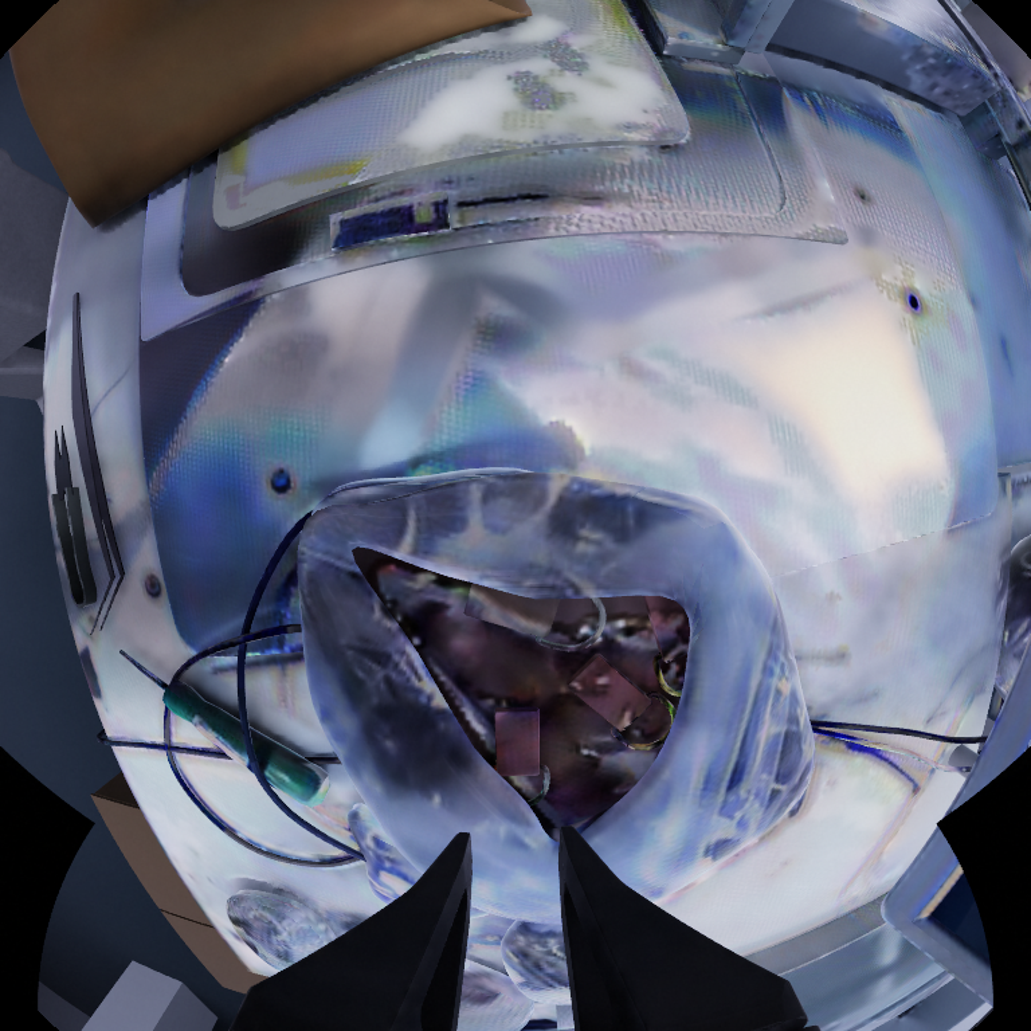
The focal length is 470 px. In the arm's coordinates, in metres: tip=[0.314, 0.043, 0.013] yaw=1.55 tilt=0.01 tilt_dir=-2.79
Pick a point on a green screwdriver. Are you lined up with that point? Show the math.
Green screwdriver: pixel (208, 725)
Spot straight below the gripper: (515, 737)
Offset right in the image ≈ -0.140 m
Offset up in the image ≈ -0.017 m, after correcting for the viewing angle (in raw pixels, the point is above the landing spot)
Image right, in the arm's axes = (cos(yaw), sin(yaw)) = (cos(1.55), sin(1.55)) = (0.021, 1.000)
Image up, in the arm's axes = (-sin(yaw), cos(yaw)) = (-1.000, 0.021)
Move = offset right × image right + offset up × image up = -0.140 × (0.021, 1.000) + (-0.017) × (-1.000, 0.021) = (0.014, -0.140) m
Target = tip + move = (0.314, 0.043) + (0.014, -0.140) = (0.328, -0.097) m
Length of the move = √(0.014² + (-0.140)²) = 0.141 m
Lined up (within 0.02 m)? 0.141 ≥ 0.02, so no
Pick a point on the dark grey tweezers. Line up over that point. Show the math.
Dark grey tweezers: pixel (77, 363)
Spot straight below the gripper: (515, 737)
Offset right in the image ≈ -0.233 m
Offset up in the image ≈ 0.158 m
Image right, in the arm's axes = (cos(yaw), sin(yaw)) = (cos(1.55), sin(1.55)) = (0.021, 1.000)
Image up, in the arm's axes = (-sin(yaw), cos(yaw)) = (-1.000, 0.021)
Move = offset right × image right + offset up × image up = -0.233 × (0.021, 1.000) + 0.158 × (-1.000, 0.021) = (-0.163, -0.230) m
Target = tip + move = (0.314, 0.043) + (-0.163, -0.230) = (0.151, -0.187) m
Length of the move = √((-0.163)² + (-0.230)²) = 0.282 m
Lined up already (within 0.02 m)? 0.282 ≥ 0.02, so no
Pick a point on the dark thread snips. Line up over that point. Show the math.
Dark thread snips: pixel (78, 565)
Spot straight below the gripper: (515, 737)
Offset right in the image ≈ -0.226 m
Offset up in the image ≈ 0.051 m
Image right, in the arm's axes = (cos(yaw), sin(yaw)) = (cos(1.55), sin(1.55)) = (0.021, 1.000)
Image up, in the arm's axes = (-sin(yaw), cos(yaw)) = (-1.000, 0.021)
Move = offset right × image right + offset up × image up = -0.226 × (0.021, 1.000) + 0.051 × (-1.000, 0.021) = (-0.056, -0.225) m
Target = tip + move = (0.314, 0.043) + (-0.056, -0.225) = (0.258, -0.182) m
Length of the move = √((-0.056)² + (-0.225)²) = 0.232 m
Lined up already (within 0.02 m)? 0.232 ≥ 0.02, so no
